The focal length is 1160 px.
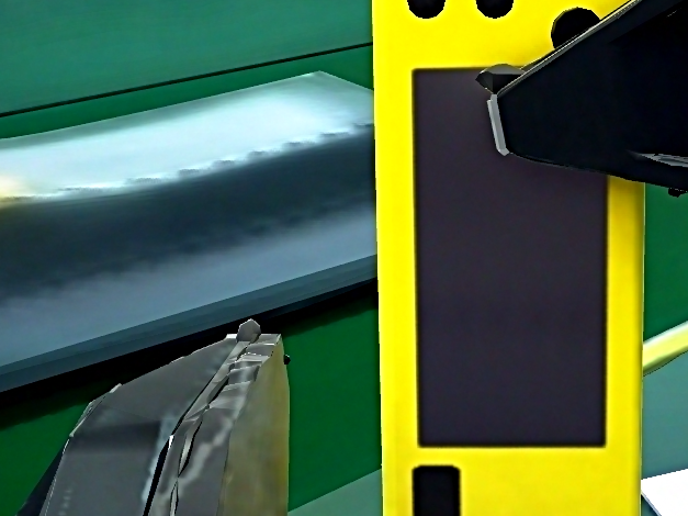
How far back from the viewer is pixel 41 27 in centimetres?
87.9

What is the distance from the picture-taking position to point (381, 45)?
0.11 metres

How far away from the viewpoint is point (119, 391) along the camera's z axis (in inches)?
3.33

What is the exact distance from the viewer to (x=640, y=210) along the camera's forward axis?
0.360ft

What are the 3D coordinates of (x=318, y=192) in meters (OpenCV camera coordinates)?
(-0.012, -0.030, 0.539)

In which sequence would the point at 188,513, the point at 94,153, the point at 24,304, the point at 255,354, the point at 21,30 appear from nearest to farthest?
the point at 188,513 → the point at 255,354 → the point at 24,304 → the point at 94,153 → the point at 21,30

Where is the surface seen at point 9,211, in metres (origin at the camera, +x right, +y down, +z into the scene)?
(-0.144, -0.020, 0.508)

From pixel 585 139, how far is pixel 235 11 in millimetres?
849

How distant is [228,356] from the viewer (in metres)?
0.10

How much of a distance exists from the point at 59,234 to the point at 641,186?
15.99 inches

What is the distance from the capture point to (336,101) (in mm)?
666

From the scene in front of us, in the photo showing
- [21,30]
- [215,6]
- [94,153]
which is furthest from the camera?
[215,6]

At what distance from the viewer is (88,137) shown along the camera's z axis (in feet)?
2.00

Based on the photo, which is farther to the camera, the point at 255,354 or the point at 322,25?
the point at 322,25

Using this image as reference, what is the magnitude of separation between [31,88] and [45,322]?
0.35 metres

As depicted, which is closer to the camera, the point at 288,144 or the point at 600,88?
the point at 600,88

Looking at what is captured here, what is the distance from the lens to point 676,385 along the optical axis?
39.7 cm

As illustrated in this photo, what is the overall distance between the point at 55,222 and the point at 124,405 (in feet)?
1.42

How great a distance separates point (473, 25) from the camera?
0.11 meters

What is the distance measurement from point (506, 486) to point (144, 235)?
1.283 feet

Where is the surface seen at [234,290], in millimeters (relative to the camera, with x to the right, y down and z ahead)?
(-42, 12, 449)

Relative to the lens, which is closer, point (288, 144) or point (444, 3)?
point (444, 3)
